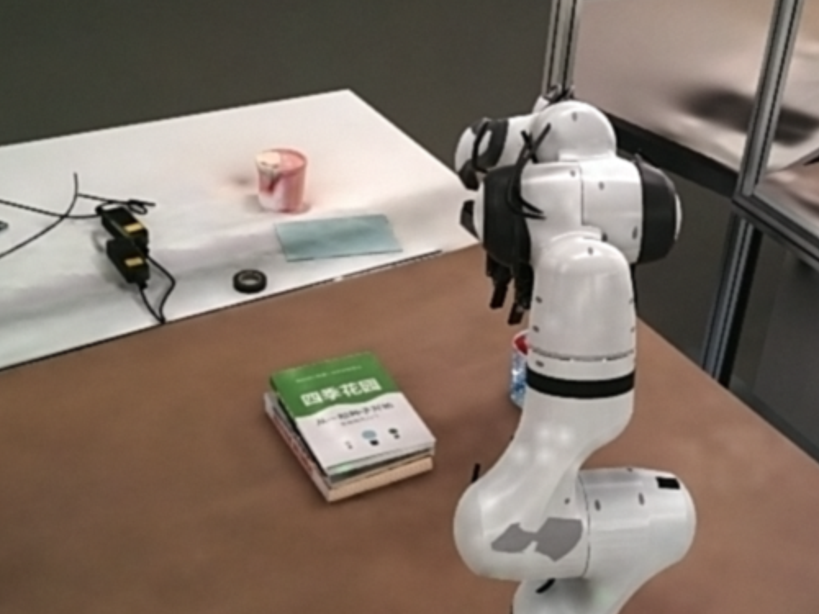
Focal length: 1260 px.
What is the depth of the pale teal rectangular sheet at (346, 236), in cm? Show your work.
Physical span ≈ 22.1 cm
Endpoints: (280, 242), (393, 232)
Apparent span = √((393 − 280)² + (242 − 232)²) = 113 px
Distance from the camera = focal length × physical span ÷ apparent span = 1260 × 22.1 ÷ 113 = 246.4 cm
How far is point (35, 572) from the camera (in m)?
1.650
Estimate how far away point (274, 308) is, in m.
2.221
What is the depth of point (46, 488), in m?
1.784
